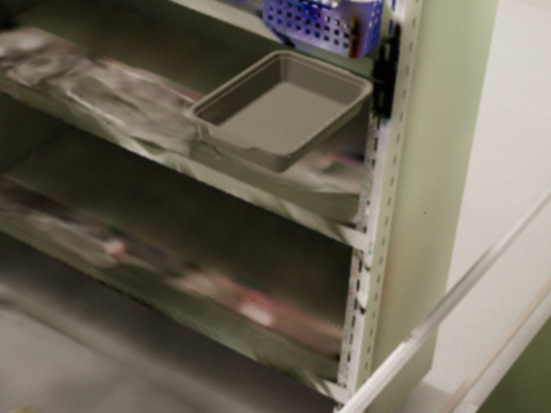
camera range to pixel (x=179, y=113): 2.37m
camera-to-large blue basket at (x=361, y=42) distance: 1.91m
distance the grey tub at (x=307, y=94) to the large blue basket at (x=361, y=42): 0.56m
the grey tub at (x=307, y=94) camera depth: 2.47m
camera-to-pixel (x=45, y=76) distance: 2.45m
